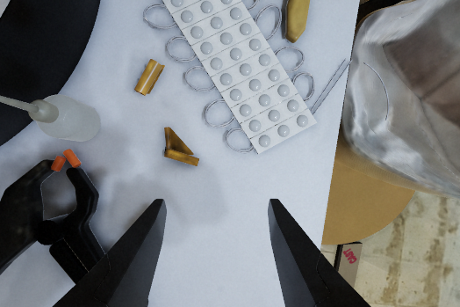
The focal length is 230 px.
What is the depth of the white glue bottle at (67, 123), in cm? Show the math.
Real span ≈ 3.8 cm
Edges: (63, 138), (76, 99)
Apparent span = √((76 - 63)² + (138 - 99)²) = 41 px
Depth = focal length · real span / apparent span = 230 · 3.8 / 41 = 21.3 cm
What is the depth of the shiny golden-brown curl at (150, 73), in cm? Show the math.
Real span ≈ 3.8 cm
Edges: (140, 94), (157, 62)
Apparent span = √((157 - 140)² + (94 - 62)²) = 36 px
Depth = focal length · real span / apparent span = 230 · 3.8 / 36 = 24.3 cm
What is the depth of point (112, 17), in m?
0.255
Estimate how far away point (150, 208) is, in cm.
10.5
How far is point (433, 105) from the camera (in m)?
0.681
